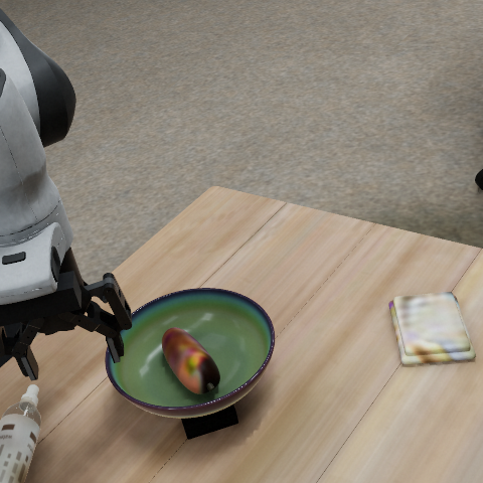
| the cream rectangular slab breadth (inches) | 3.2 |
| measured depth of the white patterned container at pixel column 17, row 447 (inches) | 32.3 |
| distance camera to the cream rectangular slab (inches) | 33.9 |
